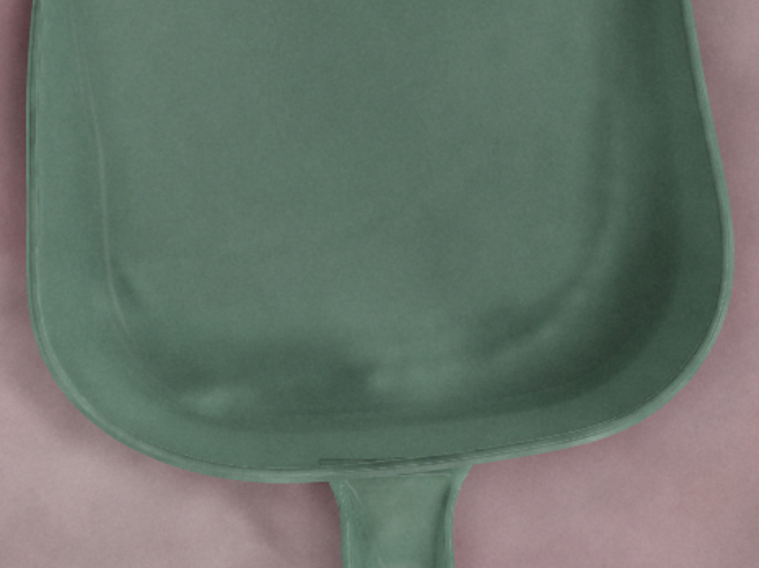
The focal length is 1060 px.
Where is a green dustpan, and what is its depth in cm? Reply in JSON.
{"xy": [315, 240], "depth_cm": 22.7}
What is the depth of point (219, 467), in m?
0.20
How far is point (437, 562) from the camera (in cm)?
20.0
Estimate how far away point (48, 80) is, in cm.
21.9
